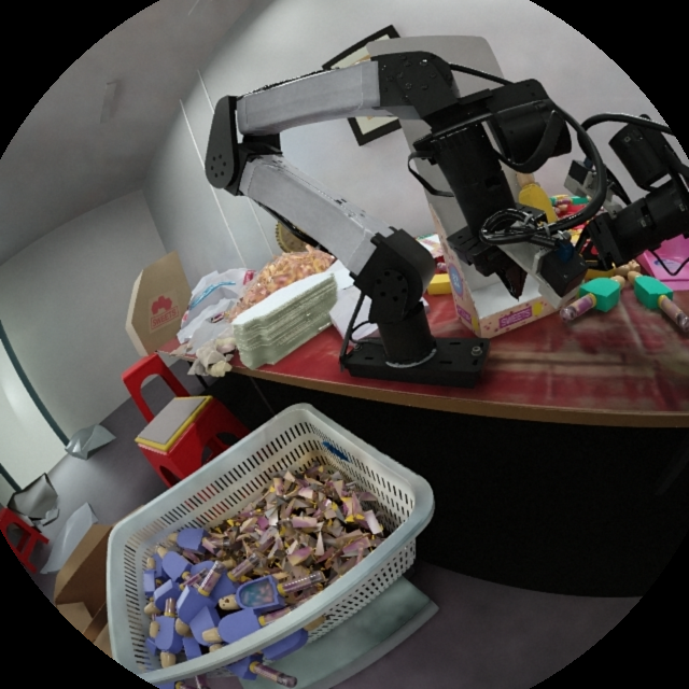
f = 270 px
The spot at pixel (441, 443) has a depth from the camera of 936 mm.
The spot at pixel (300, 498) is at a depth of 489 mm.
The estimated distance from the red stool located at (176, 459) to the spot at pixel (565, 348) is 954 mm.
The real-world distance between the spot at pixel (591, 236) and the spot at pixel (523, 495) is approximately 758 mm.
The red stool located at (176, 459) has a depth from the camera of 662 mm.
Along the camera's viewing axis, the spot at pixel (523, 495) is 606 mm out.
